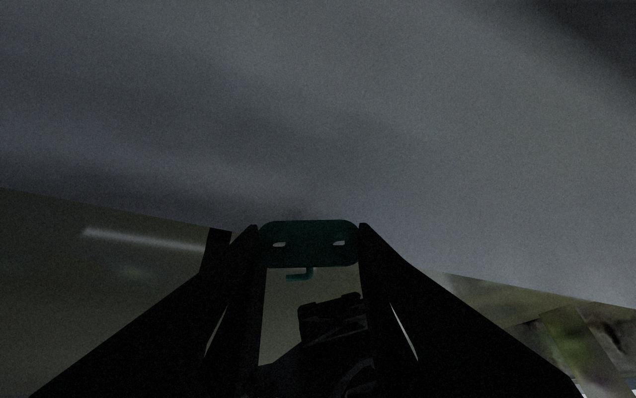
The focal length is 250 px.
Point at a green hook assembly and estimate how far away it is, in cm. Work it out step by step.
Position in the image: (307, 243)
Endpoints: (256, 251), (360, 249)
Apparent size = sqrt((360 - 256)**2 + (251 - 249)**2) = 104 px
Actual size ~ 4.4 cm
Depth = focal length * actual size / apparent size = 250 * 4.4 / 104 = 10.6 cm
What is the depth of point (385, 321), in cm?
9.3
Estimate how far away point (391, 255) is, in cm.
8.2
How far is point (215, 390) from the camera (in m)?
0.081
